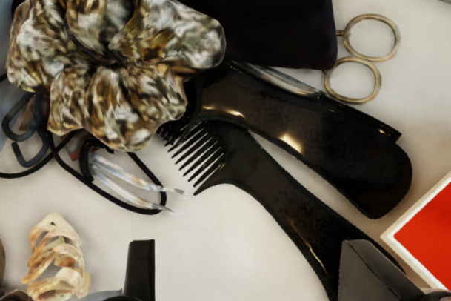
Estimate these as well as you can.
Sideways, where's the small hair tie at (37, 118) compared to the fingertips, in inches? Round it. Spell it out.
four inches to the left
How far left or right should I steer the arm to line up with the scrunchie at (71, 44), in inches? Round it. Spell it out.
three inches to the left
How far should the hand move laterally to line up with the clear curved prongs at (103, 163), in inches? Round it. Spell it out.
two inches to the left
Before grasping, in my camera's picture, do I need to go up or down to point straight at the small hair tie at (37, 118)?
up
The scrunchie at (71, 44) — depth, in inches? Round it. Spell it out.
eleven inches
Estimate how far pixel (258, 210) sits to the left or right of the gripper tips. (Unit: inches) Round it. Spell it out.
one inch to the right
